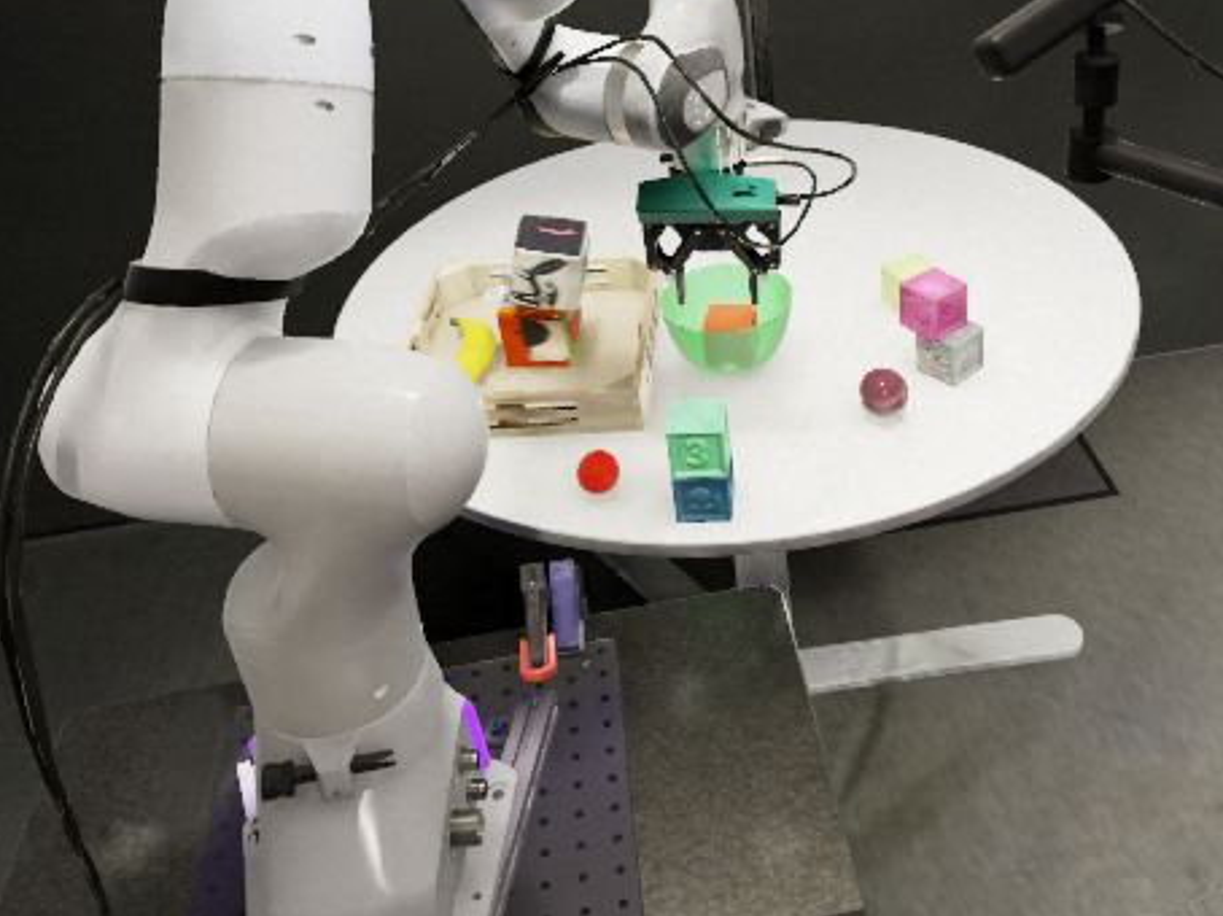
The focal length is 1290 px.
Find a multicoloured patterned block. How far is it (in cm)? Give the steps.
Location: (521, 348)
Endpoints: (498, 329), (581, 341)
Span in the image = sqrt((581 - 498)**2 + (341 - 329)**2) = 84 px
Physical span ~ 9.6 cm
Distance from the camera = focal length * physical span / span in the image = 1290 * 9.6 / 84 = 147.4 cm
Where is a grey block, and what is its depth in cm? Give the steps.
Location: (952, 367)
Endpoints: (916, 354), (982, 354)
Span in the image = 982 - 916 = 66 px
Physical span ~ 7.2 cm
Distance from the camera = focal length * physical span / span in the image = 1290 * 7.2 / 66 = 140.7 cm
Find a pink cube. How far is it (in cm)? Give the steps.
Location: (933, 289)
Endpoints: (900, 304), (966, 304)
Span in the image = 966 - 900 = 66 px
Physical span ~ 7.1 cm
Distance from the camera = focal length * physical span / span in the image = 1290 * 7.1 / 66 = 138.8 cm
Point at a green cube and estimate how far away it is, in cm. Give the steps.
Location: (704, 418)
Endpoints: (697, 398), (697, 476)
Span in the image = 476 - 398 = 78 px
Physical span ~ 7.4 cm
Distance from the camera = focal length * physical span / span in the image = 1290 * 7.4 / 78 = 122.4 cm
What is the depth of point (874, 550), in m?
2.26
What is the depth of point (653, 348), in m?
1.49
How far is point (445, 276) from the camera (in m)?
1.59
